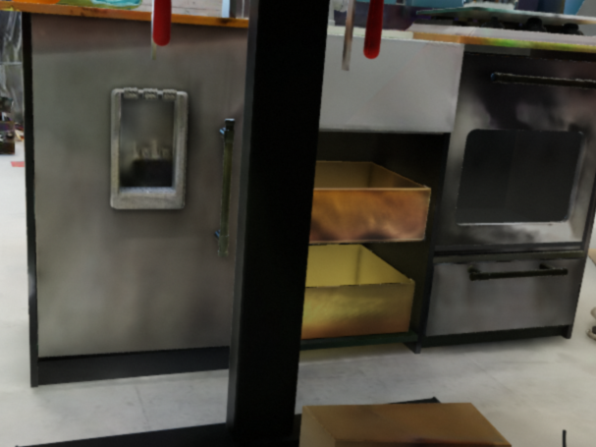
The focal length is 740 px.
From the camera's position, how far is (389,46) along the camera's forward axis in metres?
1.163

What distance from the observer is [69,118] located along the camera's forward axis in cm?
103.7

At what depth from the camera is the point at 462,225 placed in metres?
1.336

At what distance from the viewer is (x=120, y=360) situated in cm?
117.0

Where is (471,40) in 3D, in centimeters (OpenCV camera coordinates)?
(28.2, -29.7, 120.9)

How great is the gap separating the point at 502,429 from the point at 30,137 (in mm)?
818

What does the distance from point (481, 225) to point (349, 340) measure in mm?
321

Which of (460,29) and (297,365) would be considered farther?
(460,29)

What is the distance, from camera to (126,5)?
3.556 feet

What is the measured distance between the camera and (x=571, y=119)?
4.437ft

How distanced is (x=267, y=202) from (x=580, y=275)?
0.833 meters

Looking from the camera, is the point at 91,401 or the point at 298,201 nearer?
the point at 298,201

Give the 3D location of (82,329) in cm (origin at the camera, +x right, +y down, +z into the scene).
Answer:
(-33.3, 16.4, 112.8)

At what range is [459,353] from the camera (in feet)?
4.532

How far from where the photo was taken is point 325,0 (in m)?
0.828

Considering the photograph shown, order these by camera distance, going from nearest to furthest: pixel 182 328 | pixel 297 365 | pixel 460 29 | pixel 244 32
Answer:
pixel 297 365 < pixel 244 32 < pixel 182 328 < pixel 460 29

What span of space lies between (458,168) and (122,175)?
579 mm
